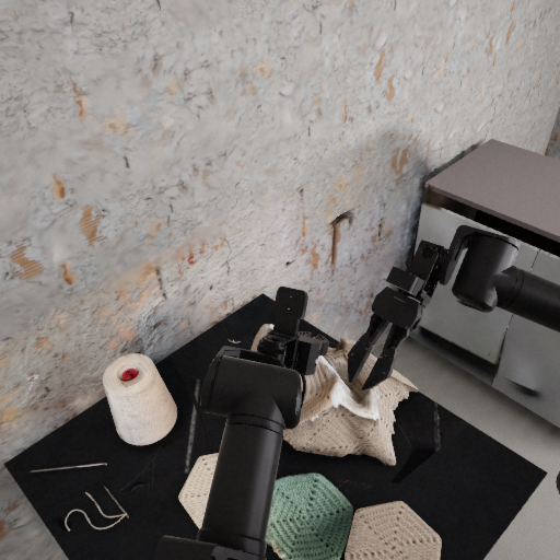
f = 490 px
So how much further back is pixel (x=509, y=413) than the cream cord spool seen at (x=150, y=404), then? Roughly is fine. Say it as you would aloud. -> ninety-four centimetres
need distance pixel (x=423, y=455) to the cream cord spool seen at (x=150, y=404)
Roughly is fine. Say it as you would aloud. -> fifty-four centimetres
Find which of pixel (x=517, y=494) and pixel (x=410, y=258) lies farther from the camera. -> pixel (x=410, y=258)
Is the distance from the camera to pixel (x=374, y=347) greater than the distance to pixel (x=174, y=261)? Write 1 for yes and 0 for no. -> 1
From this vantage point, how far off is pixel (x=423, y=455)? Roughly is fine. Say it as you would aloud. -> ninety-seven centimetres
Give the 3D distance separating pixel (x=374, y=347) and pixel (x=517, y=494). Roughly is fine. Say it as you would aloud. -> one hundred twenty-two centimetres
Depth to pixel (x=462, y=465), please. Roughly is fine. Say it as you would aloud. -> ninety-five centimetres
